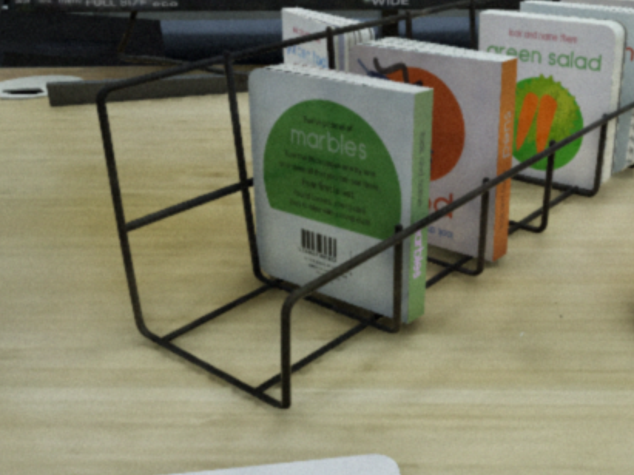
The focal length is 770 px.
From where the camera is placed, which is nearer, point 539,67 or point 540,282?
point 540,282

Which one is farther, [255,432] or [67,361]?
[67,361]

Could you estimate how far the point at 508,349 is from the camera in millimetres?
316

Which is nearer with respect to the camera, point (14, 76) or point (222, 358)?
point (222, 358)

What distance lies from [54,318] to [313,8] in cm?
46.7

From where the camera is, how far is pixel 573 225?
0.427 m

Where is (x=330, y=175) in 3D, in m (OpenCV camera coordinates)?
(0.006, -0.027, 0.334)

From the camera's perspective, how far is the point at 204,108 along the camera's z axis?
696mm

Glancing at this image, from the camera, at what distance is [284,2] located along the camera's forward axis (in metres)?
0.740

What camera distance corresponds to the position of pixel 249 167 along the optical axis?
1.788 ft

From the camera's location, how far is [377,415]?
11.09 inches

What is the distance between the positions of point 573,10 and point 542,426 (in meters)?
0.308

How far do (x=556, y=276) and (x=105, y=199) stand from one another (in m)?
0.283

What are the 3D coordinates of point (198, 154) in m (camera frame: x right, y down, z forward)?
(-0.086, -0.060, 0.575)

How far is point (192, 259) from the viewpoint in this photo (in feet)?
1.353

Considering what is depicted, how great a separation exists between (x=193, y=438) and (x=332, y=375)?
6.0cm

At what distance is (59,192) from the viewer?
0.517 m
